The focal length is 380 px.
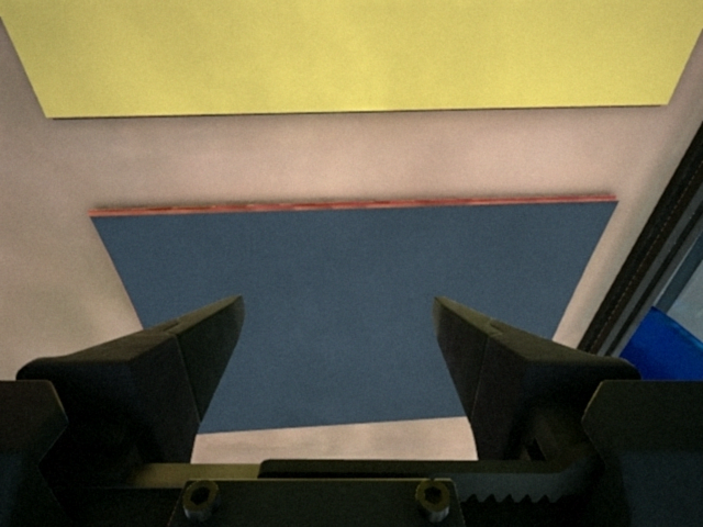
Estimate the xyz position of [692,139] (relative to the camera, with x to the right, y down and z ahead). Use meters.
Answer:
(0.191, -0.069, 0.215)

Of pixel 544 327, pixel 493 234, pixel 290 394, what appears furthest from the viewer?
pixel 290 394

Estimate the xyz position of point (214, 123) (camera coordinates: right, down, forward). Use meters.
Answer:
(-0.068, -0.070, 0.191)

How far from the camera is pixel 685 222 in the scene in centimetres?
22.5

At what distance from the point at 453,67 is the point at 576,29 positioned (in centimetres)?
5.6

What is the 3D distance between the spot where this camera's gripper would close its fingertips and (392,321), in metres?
0.12

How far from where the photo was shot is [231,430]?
348 mm

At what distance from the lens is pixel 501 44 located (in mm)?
175

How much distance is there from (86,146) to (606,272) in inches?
13.09

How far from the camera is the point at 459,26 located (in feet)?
0.56

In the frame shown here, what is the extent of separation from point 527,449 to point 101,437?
0.10 metres

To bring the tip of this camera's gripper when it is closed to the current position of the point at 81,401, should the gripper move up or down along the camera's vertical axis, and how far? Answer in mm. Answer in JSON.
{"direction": "down", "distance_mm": 17}

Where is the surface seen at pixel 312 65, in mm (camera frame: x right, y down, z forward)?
(-18, -90, 174)

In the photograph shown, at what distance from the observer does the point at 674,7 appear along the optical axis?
171 millimetres

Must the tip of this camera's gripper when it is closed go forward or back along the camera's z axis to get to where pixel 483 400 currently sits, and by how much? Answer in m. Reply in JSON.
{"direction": "back", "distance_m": 0.049}

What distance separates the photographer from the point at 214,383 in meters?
0.14

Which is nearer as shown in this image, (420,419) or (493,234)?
(493,234)

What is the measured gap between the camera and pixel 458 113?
0.647 ft

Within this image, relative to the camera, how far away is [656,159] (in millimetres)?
222

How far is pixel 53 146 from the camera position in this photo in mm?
192

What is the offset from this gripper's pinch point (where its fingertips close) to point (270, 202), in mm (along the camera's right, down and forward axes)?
(-41, -52, 55)

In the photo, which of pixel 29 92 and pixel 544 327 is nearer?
pixel 29 92

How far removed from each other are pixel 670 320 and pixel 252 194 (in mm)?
1615

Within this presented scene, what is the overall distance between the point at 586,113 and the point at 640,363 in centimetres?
142.5

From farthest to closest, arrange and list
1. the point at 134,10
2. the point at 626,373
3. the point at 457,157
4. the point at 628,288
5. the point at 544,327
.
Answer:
the point at 544,327, the point at 628,288, the point at 457,157, the point at 134,10, the point at 626,373

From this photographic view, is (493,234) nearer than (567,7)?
No

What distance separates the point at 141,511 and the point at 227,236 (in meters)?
0.16
